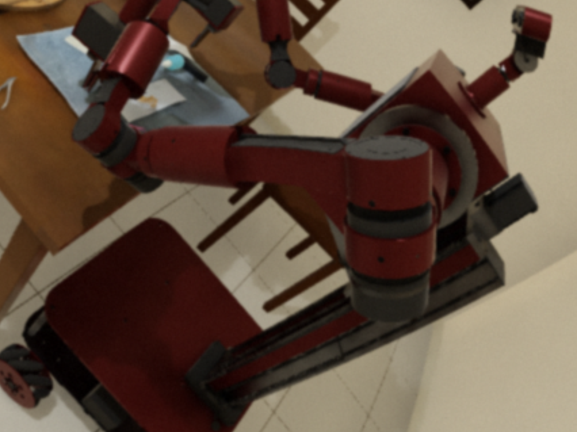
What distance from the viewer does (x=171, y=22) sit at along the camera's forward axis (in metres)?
1.330

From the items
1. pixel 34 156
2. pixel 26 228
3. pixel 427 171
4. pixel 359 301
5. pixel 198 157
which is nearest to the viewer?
pixel 427 171

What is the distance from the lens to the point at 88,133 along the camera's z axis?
595mm

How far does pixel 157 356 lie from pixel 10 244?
510 millimetres

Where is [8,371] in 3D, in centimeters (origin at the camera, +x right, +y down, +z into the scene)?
(-69.3, 39.2, 104.4)

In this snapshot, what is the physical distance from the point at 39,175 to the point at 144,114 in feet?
1.027

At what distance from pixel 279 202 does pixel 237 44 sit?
0.562 meters

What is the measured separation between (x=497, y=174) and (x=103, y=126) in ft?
1.759

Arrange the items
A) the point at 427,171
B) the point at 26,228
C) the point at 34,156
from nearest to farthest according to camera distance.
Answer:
1. the point at 427,171
2. the point at 34,156
3. the point at 26,228

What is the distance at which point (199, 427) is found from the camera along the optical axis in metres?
1.158

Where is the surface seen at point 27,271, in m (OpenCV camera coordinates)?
(-0.520, 0.107, 0.882)

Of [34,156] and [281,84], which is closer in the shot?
[34,156]

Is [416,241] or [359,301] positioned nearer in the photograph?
[416,241]

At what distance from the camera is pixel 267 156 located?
1.681 feet

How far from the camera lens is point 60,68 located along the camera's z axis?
2.929 ft

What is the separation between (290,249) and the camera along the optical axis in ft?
7.743

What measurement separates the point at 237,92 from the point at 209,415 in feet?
2.867

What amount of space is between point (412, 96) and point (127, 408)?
905mm

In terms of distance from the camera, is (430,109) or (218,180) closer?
(218,180)

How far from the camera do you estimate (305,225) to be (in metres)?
1.765

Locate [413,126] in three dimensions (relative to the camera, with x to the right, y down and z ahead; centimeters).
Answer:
(16.7, -11.6, 62.8)

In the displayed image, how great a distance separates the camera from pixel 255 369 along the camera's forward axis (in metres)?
1.105

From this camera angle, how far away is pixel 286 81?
1.064m
